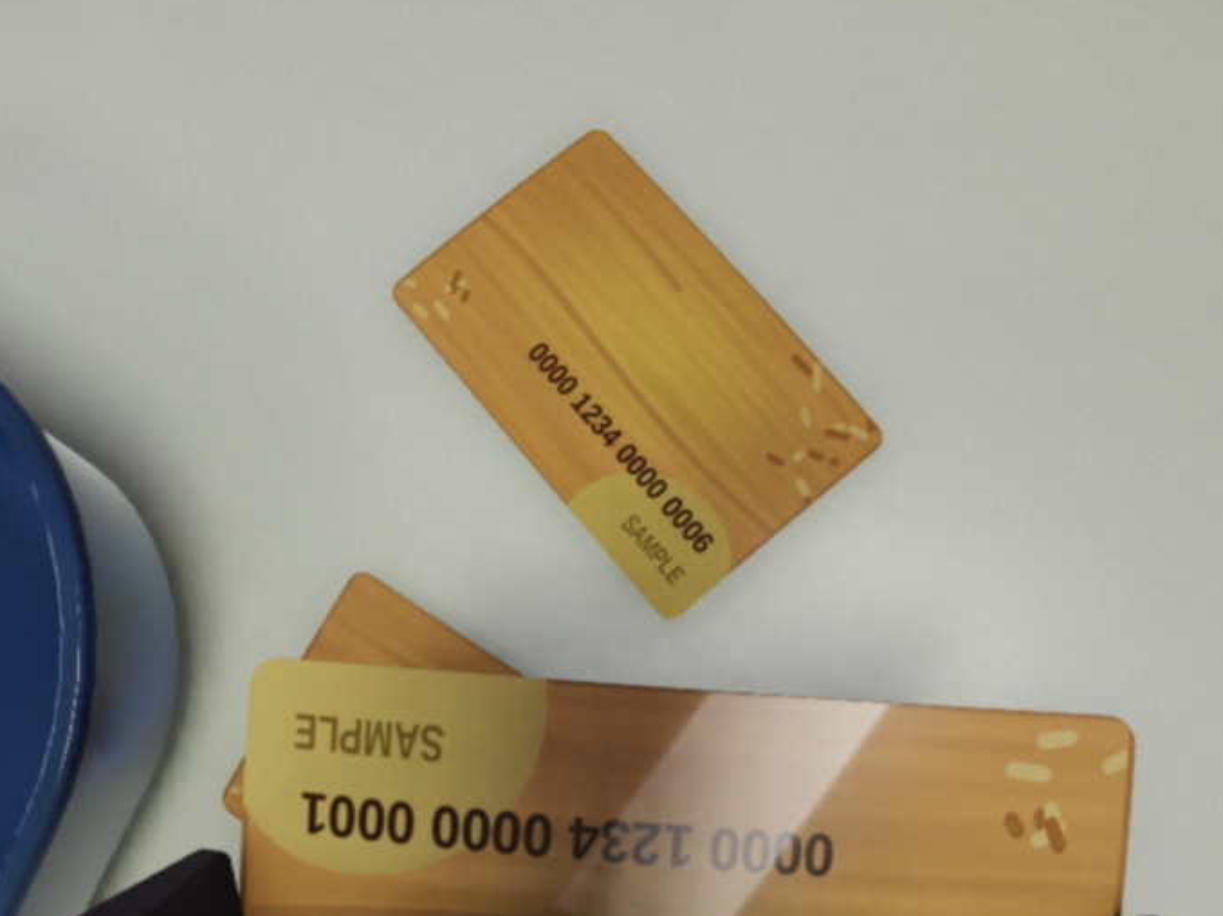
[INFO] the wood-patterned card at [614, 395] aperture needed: 5.4 cm
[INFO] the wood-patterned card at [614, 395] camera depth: 22.0 cm
